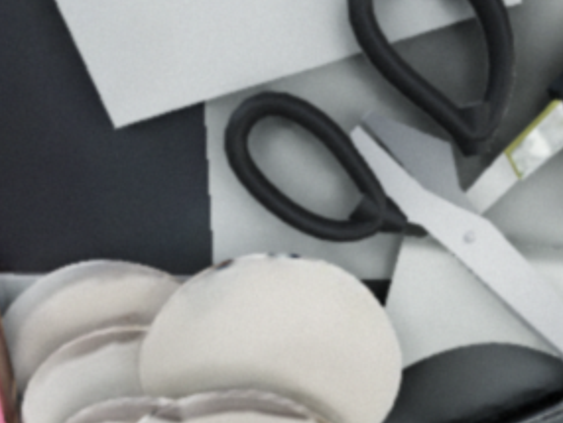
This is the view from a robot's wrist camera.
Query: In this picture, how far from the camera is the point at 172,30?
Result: Close to 12.4 centimetres.
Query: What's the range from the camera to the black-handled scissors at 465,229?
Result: I'd estimate 12.6 centimetres.
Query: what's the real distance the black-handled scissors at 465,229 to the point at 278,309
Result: I get 5.9 centimetres.
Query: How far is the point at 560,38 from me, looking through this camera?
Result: Roughly 12.3 centimetres from the viewpoint.
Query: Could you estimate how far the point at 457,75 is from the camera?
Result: The depth is 12.7 centimetres.
